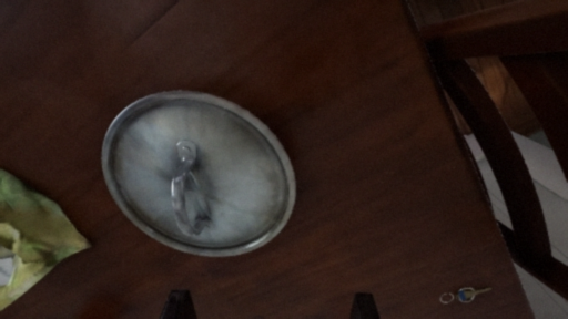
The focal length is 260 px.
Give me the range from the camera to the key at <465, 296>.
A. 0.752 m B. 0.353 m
B.

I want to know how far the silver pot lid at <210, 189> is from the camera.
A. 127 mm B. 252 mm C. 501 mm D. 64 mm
B.

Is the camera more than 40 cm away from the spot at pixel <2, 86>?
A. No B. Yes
A.

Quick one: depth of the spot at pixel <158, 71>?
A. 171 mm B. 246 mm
B.

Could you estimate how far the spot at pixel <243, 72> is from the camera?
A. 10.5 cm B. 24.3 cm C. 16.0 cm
B.

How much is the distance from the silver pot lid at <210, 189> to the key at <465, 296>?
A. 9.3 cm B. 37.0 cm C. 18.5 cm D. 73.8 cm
B.

